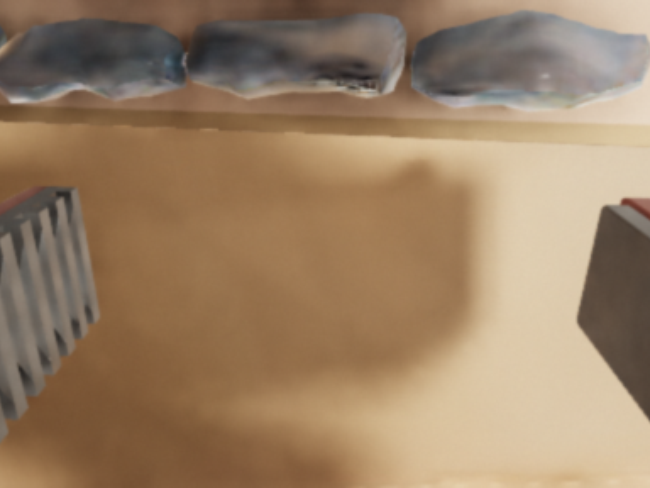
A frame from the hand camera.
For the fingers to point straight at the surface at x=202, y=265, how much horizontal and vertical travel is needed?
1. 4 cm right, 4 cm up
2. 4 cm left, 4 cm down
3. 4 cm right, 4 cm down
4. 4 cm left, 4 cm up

2.

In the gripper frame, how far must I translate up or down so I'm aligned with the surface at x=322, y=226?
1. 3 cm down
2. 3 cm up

1.

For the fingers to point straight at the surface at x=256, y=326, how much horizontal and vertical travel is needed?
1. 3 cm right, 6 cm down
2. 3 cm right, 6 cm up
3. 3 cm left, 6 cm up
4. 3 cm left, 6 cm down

4.

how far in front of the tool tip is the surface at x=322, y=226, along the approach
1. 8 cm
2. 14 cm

1.

